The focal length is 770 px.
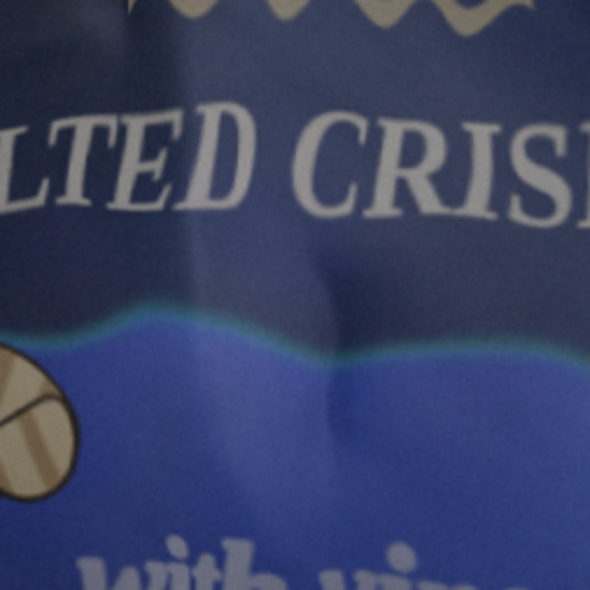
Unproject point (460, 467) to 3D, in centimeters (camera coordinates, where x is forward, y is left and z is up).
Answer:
(7.9, -1.6, -1.7)

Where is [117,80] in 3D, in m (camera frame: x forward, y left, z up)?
(0.076, 0.018, 0.022)

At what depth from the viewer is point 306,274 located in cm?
8.0

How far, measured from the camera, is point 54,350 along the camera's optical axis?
81 mm

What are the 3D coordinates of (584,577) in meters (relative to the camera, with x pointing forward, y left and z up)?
(0.079, -0.028, -0.027)

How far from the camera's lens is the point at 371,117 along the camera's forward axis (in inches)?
3.01

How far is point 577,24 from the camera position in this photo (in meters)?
0.08

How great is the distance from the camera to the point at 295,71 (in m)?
0.07

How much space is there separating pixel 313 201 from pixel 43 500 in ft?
0.14

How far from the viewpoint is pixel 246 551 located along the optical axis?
8.1 cm

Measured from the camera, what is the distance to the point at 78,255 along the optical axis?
0.263 feet

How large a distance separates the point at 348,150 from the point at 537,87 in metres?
0.02

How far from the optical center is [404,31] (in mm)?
75

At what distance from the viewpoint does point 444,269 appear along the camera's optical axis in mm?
78
